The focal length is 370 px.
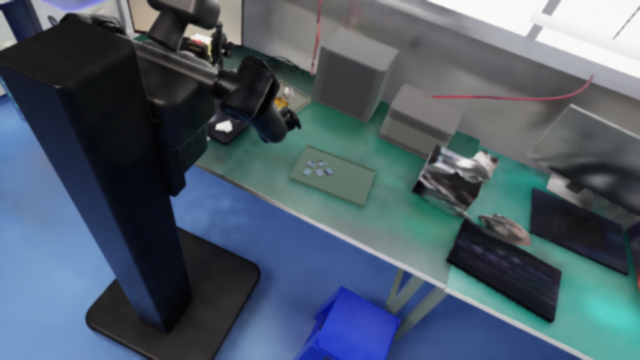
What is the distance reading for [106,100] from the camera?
0.690 meters

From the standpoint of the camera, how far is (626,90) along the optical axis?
1.531 metres

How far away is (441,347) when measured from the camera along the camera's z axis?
1915 millimetres

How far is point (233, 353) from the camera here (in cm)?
172.9

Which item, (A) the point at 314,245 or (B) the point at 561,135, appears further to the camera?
(A) the point at 314,245

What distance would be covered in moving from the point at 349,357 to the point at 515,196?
0.976 metres

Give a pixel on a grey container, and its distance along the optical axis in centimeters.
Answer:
(350,56), 155.2 centimeters

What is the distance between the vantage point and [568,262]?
4.625ft

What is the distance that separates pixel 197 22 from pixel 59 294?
161.7 centimetres

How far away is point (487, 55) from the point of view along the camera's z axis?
65.89 inches

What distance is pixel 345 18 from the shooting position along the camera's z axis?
1.840 metres

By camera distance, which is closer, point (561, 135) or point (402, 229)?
point (402, 229)

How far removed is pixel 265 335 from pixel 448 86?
1546mm

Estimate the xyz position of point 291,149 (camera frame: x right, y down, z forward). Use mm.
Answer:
(-121, -129, 1546)

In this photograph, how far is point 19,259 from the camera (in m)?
1.838

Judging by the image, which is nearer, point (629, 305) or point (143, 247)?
point (143, 247)

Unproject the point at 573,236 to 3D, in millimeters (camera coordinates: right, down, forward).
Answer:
(1026, 229, 1479)

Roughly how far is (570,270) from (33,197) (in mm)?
2672
